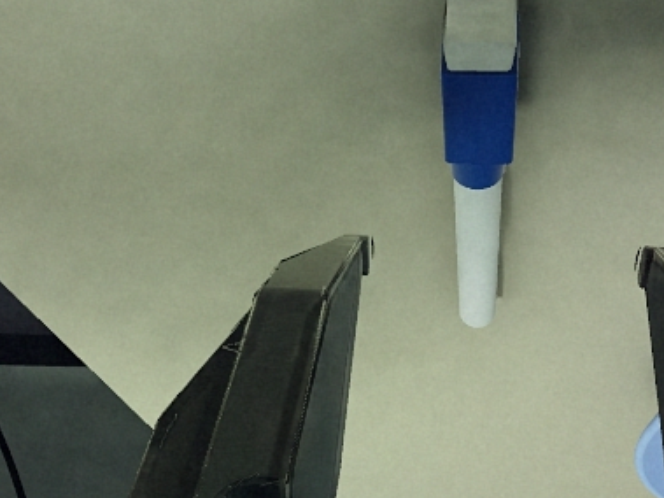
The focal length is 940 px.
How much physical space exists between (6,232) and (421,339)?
108mm

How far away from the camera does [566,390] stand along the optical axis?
274 millimetres

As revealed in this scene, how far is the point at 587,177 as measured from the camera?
0.180 meters

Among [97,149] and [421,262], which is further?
[421,262]

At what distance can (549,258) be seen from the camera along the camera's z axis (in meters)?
0.208

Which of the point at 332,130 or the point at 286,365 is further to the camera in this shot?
the point at 332,130

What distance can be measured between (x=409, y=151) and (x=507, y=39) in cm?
5.1

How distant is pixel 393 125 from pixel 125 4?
2.01 inches

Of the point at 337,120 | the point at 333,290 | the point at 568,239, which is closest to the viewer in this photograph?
the point at 333,290

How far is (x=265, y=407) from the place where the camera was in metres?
0.083

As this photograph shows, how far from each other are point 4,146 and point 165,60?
0.048 m

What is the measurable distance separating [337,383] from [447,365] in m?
0.166

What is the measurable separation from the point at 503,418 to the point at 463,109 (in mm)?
177

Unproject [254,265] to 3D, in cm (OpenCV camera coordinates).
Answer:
(-1.8, 0.4, 22.6)

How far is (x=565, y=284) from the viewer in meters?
0.218

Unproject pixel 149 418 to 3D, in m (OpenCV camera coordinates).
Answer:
(-0.064, 0.059, 0.335)

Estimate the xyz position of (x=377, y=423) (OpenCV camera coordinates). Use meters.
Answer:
(0.015, 0.059, 0.316)

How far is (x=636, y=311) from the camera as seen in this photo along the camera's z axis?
226 millimetres

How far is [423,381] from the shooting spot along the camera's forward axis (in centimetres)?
27.9

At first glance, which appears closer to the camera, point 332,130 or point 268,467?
point 268,467

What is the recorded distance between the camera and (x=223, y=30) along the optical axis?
15.5cm

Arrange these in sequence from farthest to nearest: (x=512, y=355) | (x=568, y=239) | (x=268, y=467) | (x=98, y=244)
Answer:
(x=512, y=355) > (x=98, y=244) > (x=568, y=239) > (x=268, y=467)

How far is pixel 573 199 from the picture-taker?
0.187 m
